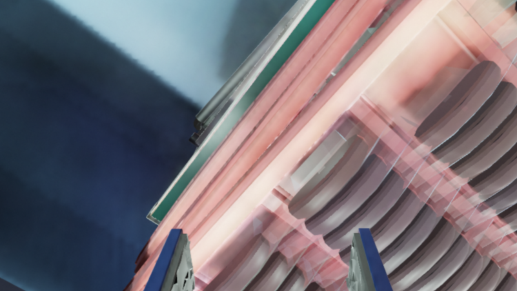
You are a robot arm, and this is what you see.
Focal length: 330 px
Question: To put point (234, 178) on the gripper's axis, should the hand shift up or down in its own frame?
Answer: Down

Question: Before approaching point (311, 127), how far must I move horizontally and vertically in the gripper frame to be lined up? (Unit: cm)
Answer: 3.1 cm to the right and 4.2 cm down

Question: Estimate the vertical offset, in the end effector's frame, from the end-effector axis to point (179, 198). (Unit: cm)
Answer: 21.8 cm down

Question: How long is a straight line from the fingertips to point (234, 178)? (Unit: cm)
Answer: 25.7 cm

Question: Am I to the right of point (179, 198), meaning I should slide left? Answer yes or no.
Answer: Yes

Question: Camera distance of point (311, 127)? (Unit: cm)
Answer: 29.0 cm

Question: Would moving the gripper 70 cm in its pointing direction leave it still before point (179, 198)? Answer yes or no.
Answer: No

